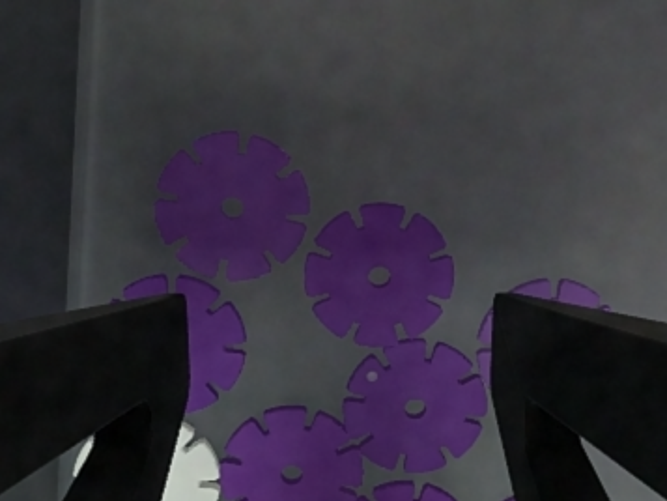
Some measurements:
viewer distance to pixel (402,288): 5.2 in
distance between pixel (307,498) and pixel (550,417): 3.7 in
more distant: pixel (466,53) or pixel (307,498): Pixel (307,498)
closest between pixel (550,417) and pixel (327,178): Pixel (550,417)
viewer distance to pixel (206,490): 5.9 in
